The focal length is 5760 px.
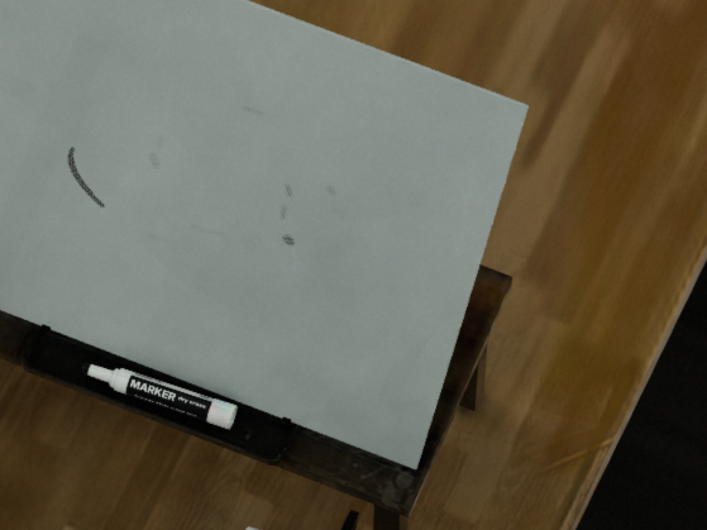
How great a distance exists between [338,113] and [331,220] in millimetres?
82

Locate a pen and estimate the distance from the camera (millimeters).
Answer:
(197, 404), 4118 millimeters

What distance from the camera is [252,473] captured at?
4331 millimetres

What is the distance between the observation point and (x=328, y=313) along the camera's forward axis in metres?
4.083

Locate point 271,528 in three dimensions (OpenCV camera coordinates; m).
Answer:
(-0.062, 0.197, 4.313)

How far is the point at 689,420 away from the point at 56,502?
980 millimetres

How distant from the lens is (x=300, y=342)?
13.445 ft

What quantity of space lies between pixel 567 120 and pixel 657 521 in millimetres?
748

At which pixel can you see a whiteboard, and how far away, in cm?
(149,100), 406.0 cm

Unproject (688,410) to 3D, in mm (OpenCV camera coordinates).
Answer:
(300, 130, 5152)

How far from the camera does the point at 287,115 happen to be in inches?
158.79

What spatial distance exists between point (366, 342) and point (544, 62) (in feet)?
1.519

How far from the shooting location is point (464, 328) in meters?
4.166

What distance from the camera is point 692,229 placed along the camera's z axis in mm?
4414

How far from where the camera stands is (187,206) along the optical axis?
13.395ft

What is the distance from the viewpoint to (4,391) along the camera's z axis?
435.6 cm
